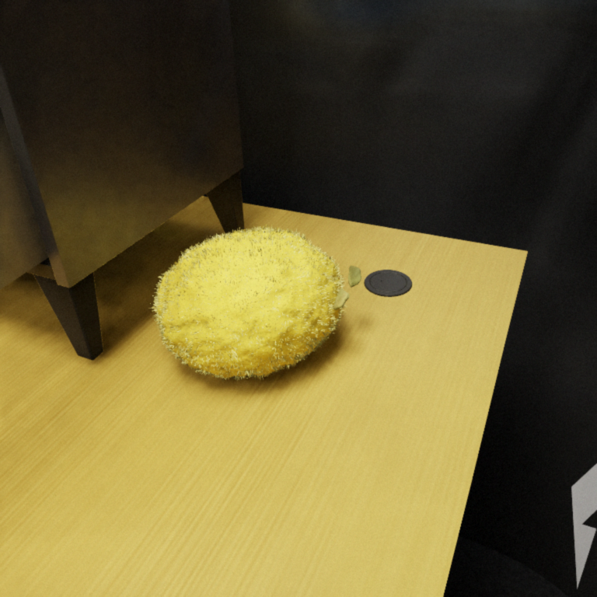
Question: Can you tell if the spot at pixel (462, 132) is closer to the camera than the spot at pixel (244, 443)?
Answer: Nope

Question: Is the spot at pixel (504, 500) out past 70 cm from the camera?
Answer: Yep

Question: Looking at this photo, would you say the spot at pixel (540, 545) is nearer to the camera than the fuzzy yellow ball at (238, 282)?
Answer: Nope

Question: What is the distance between the camera and the spot at pixel (166, 46)? I need it in centimeters.
Answer: It's 50.2 cm away.

